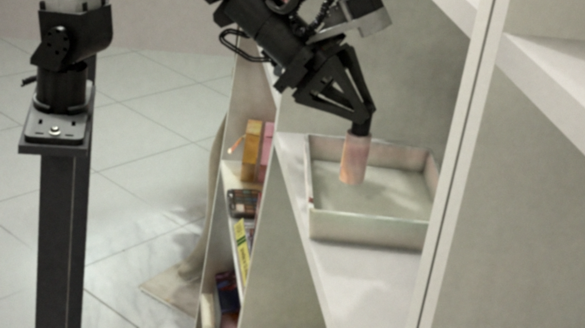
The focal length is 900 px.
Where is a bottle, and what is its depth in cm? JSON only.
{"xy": [354, 153], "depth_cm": 102.4}
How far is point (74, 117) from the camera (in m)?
1.151
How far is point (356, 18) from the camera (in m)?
0.971
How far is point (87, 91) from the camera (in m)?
1.235
